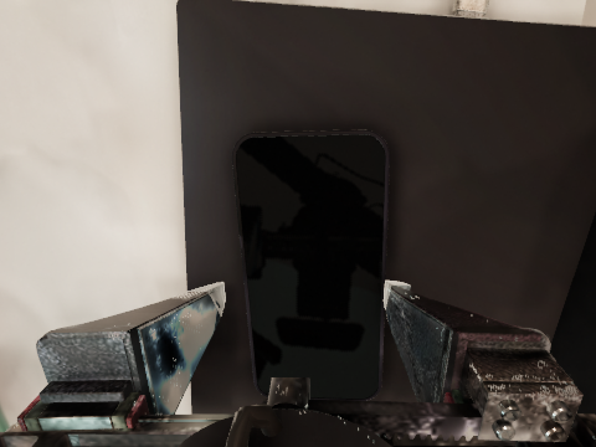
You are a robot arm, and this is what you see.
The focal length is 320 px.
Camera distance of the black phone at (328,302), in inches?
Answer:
7.2 in
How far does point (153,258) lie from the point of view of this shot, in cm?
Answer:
21.8 cm
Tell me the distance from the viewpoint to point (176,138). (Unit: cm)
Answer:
19.4 cm
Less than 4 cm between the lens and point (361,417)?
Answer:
Nope
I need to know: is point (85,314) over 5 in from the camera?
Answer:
Yep
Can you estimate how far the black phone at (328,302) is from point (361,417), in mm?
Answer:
97 mm
